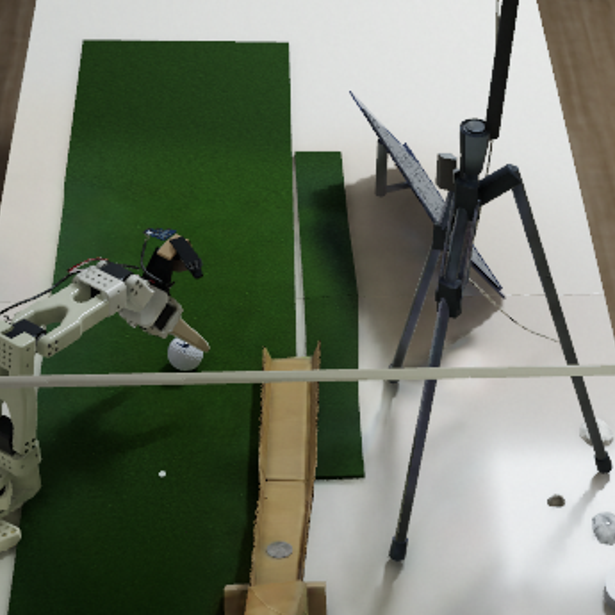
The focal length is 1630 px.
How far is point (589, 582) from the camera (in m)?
1.833
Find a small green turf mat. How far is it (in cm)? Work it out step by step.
Position in the image: (318, 173)
Edge pixels: (301, 261), (352, 258)
Size in the image = √((352 - 301)² + (261 - 258)²) = 51 px
Physical size ≈ 6.8 cm
Depth = focal length × physical size / size in the image = 1630 × 6.8 / 51 = 217.3 cm
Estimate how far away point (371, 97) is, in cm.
247.0
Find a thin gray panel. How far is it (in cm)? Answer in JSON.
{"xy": [432, 195], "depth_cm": 218.4}
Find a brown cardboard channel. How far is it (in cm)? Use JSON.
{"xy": [287, 473], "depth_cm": 189.6}
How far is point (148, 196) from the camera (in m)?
2.239
